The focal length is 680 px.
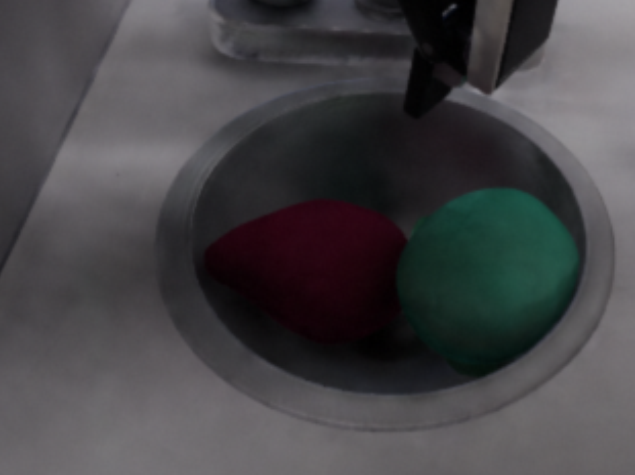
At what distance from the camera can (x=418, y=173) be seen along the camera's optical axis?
319mm

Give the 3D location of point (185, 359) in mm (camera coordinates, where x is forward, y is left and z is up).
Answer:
(223, 36, -35)

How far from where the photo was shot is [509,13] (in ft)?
0.556

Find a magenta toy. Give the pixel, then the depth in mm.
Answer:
[322,252], 251 mm

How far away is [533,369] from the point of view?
0.210 metres

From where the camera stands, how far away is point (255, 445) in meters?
0.204

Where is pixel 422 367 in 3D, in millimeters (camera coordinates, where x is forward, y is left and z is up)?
(280, -44, -52)

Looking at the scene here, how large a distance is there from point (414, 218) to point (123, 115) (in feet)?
0.422

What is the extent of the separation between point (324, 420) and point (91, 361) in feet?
0.231

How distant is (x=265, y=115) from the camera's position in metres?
0.291

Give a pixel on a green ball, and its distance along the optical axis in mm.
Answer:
[457,258], 219 mm

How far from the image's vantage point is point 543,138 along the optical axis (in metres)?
0.277

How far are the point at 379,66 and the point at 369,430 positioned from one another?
17.3 centimetres

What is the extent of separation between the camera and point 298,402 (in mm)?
210

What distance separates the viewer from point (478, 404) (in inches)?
8.03

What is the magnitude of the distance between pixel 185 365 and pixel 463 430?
84mm
